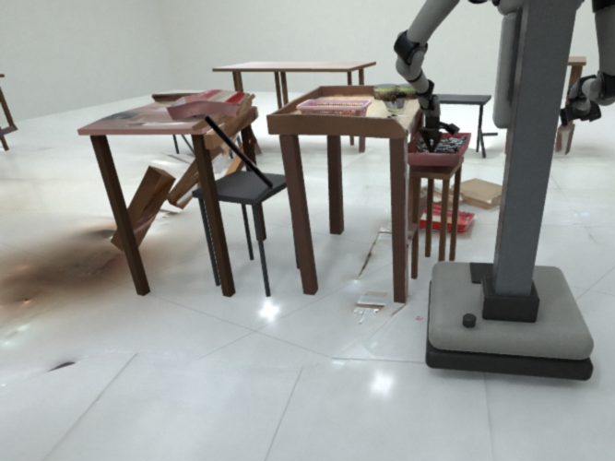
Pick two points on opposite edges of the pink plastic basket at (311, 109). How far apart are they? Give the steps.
Physical size ≈ 24.2 cm
Edge pixels: (296, 107), (367, 107)
Size in pixels = 367 - 296 = 71 px
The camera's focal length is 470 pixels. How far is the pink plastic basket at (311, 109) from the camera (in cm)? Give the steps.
Distance from the camera = focal length * physical size / size in pixels = 470 * 24.2 / 71 = 160.2 cm
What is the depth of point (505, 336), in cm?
136.4
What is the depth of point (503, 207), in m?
1.275
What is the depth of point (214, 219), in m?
1.786
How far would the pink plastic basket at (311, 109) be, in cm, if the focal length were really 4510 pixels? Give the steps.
Distance from the camera = focal length * physical size / size in pixels = 4510 * 24.2 / 71 = 1537.2 cm
